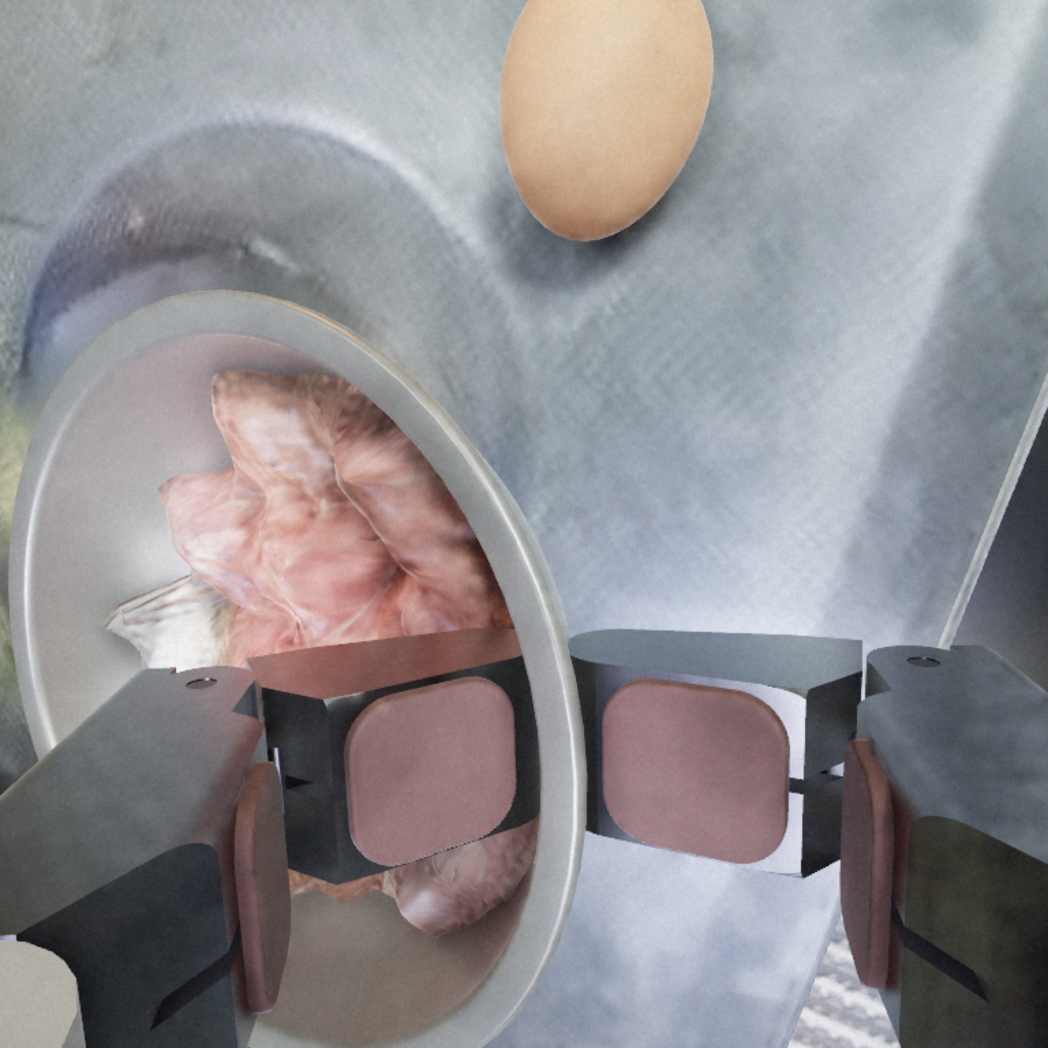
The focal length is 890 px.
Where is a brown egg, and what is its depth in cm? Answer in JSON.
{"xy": [590, 108], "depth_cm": 16.7}
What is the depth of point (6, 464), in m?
0.289
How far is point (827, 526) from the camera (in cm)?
20.4
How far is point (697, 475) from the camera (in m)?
0.213
